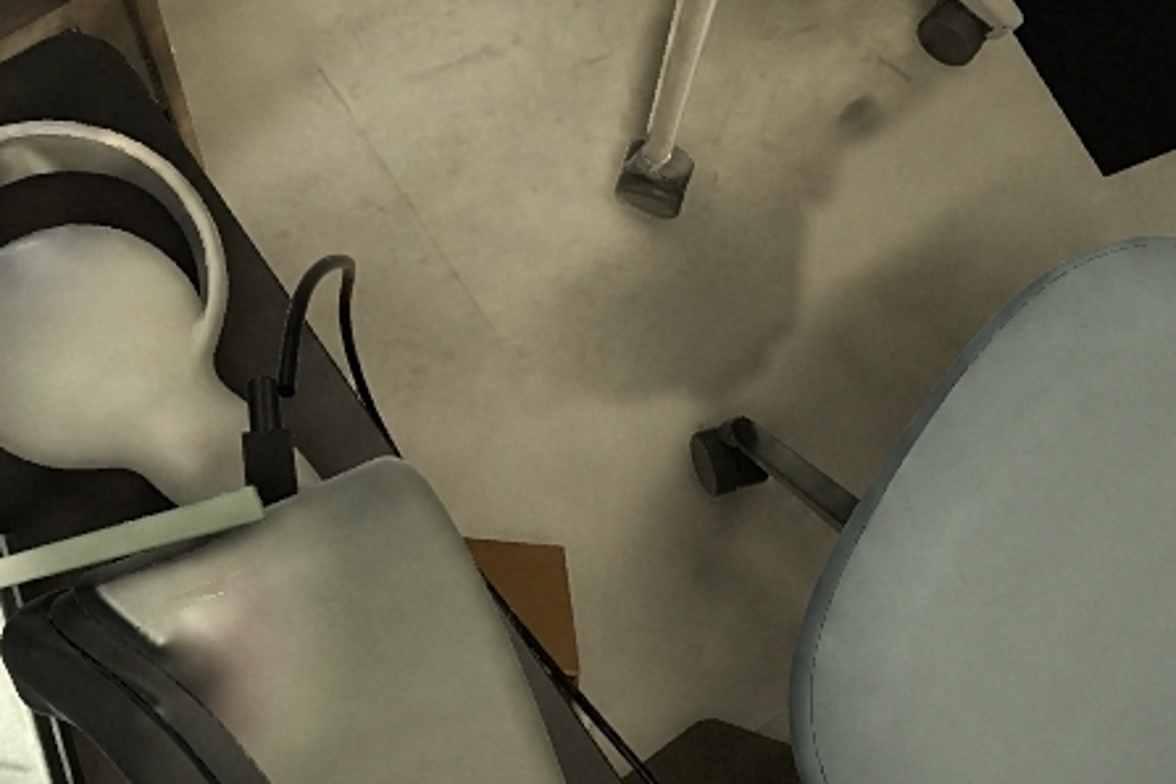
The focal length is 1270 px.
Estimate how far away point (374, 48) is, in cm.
111.5
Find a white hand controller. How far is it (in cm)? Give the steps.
Position in the image: (61, 359)
Edges: (31, 121), (83, 468)
Span in the image = √((83 − 31)² + (468 − 121)²) = 351 px
Physical span ≈ 9.9 cm
Distance from the camera = focal length × physical span ÷ span in the image = 1270 × 9.9 ÷ 351 = 35.8 cm
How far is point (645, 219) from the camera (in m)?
1.163
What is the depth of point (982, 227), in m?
1.243
